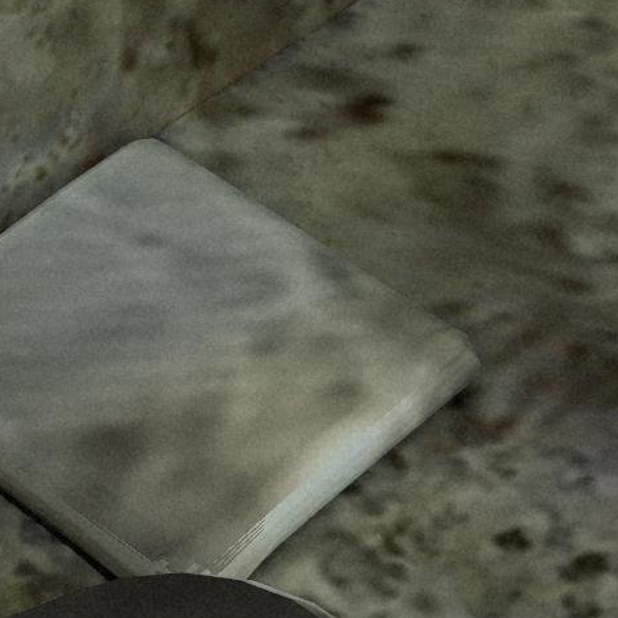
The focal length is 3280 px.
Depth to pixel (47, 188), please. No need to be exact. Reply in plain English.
Around 57 cm.
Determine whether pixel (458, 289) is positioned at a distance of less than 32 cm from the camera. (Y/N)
N
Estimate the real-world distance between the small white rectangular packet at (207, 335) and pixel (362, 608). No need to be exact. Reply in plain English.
About 5 cm.
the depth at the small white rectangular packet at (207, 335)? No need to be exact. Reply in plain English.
About 54 cm.
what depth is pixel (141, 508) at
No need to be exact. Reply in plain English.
Looks like 51 cm.
